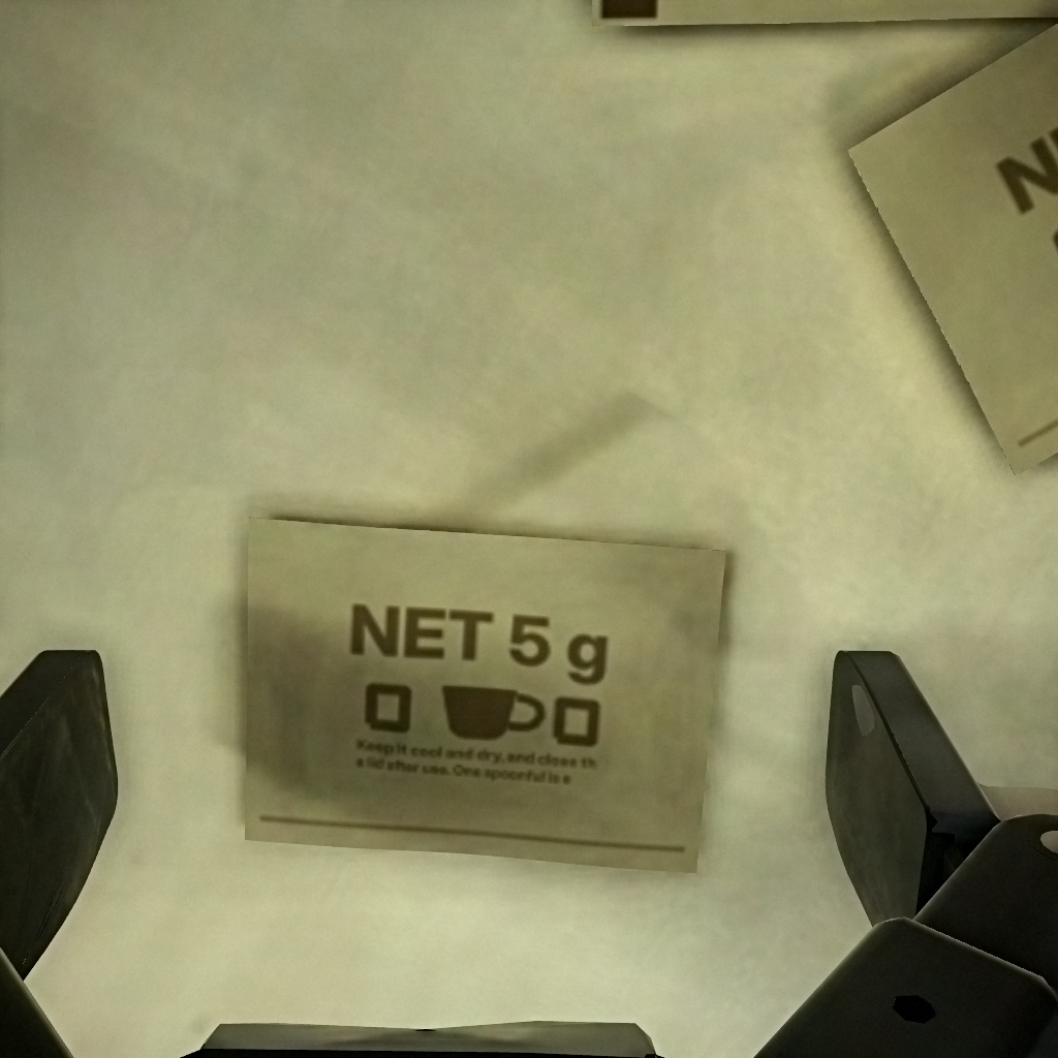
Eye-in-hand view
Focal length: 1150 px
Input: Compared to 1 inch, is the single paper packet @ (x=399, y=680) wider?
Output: Yes
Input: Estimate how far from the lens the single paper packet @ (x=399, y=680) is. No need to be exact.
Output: Roughly 0.15 meters
